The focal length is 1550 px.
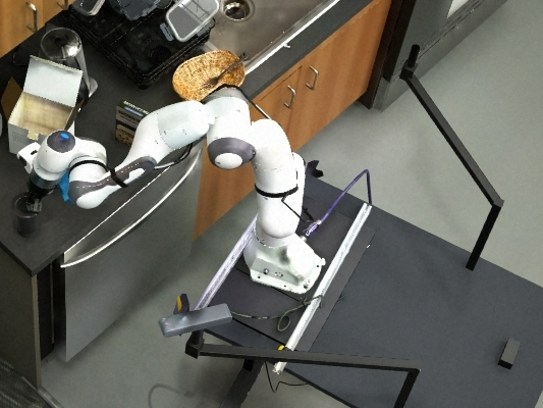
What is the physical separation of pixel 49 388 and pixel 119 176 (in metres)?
1.334

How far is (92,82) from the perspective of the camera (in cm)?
456.9

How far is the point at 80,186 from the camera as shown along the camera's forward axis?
3.924 meters

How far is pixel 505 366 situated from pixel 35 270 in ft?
4.375

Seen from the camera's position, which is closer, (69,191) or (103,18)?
(69,191)

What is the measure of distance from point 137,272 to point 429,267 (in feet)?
3.173

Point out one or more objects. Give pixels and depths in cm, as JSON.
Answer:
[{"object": "white open carton", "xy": [47, 84], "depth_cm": 433.6}, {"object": "dishwasher door", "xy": [113, 247], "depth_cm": 457.9}]

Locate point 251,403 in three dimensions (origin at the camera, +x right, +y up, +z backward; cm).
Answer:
(-6.6, -64.9, -505.6)

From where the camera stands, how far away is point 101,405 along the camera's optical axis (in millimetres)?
4996

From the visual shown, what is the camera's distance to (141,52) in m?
4.642

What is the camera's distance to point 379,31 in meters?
5.249

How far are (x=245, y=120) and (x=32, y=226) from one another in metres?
0.756

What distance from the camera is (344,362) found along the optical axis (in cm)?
392.9

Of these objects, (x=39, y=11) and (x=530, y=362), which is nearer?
(x=39, y=11)

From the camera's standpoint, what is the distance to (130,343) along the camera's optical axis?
5.119 metres

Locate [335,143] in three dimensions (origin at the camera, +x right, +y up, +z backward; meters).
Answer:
(0.232, 0.219, -5.609)

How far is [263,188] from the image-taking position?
4043 millimetres

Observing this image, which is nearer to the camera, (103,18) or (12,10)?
(12,10)
